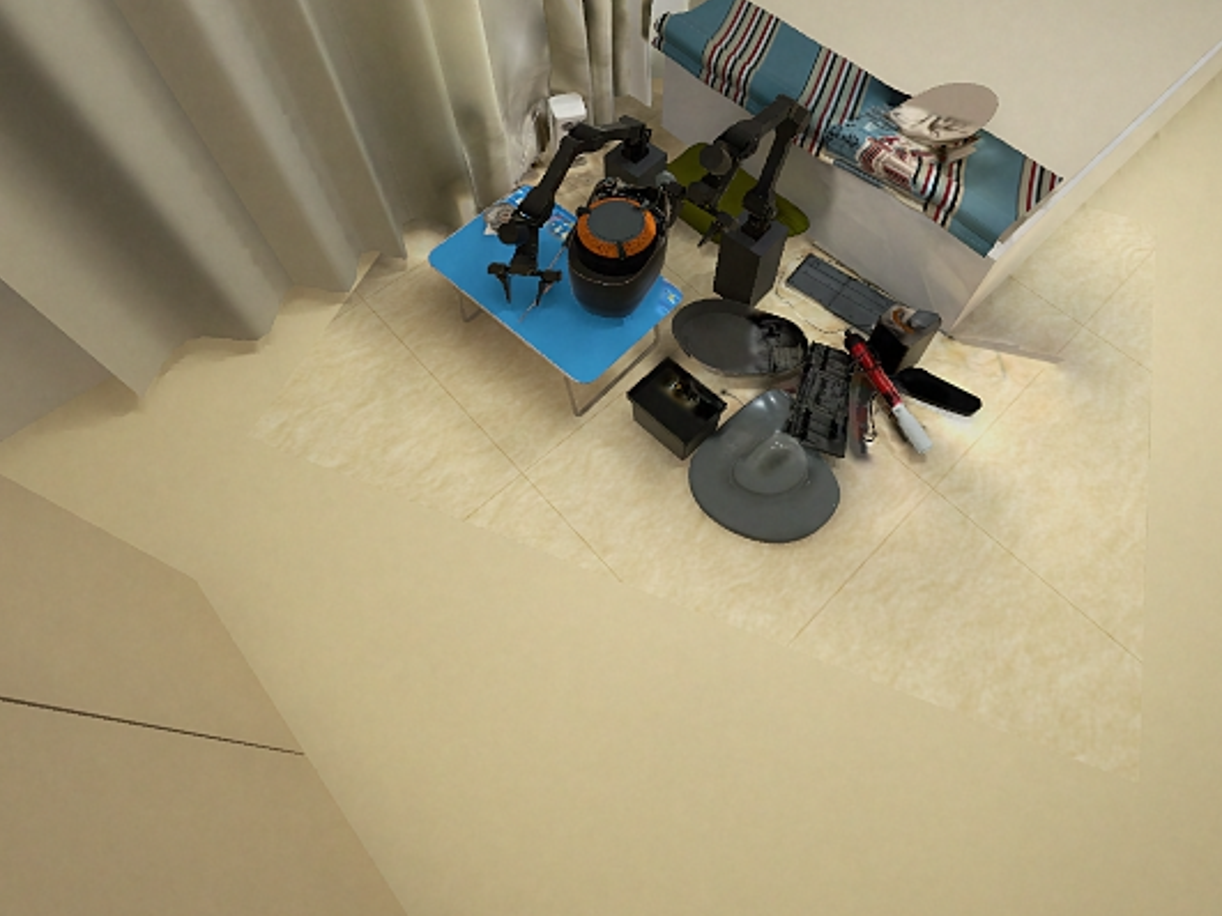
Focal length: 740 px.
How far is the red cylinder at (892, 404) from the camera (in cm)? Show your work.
Physical size ≈ 42.1 cm
Endpoints: (844, 330), (924, 453)
Apparent size = √((924 - 844)² + (453 - 330)²) = 147 px
Depth = focal length × physical size / apparent size = 740 × 42.1 / 147 = 211.9 cm
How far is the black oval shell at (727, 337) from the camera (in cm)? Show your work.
Physical size ≈ 41.2 cm
Endpoints: (672, 319), (803, 363)
Apparent size = √((803 - 672)² + (363 - 319)²) = 138 px
Depth = focal length × physical size / apparent size = 740 × 41.2 / 138 = 220.9 cm
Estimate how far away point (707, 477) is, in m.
2.011
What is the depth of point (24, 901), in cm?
67.2
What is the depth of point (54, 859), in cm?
74.1
